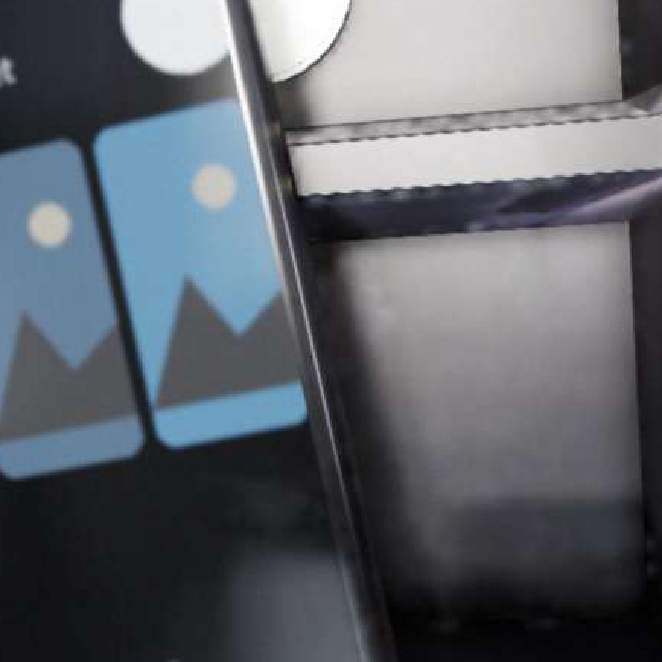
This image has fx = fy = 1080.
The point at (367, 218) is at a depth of 124 mm.
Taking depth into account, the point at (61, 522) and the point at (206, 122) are 44 mm apart.
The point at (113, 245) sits 110 mm from the camera.
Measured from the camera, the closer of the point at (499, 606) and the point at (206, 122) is the point at (206, 122).
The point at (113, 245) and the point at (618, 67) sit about 63 mm from each other.
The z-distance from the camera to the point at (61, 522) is 112 mm.
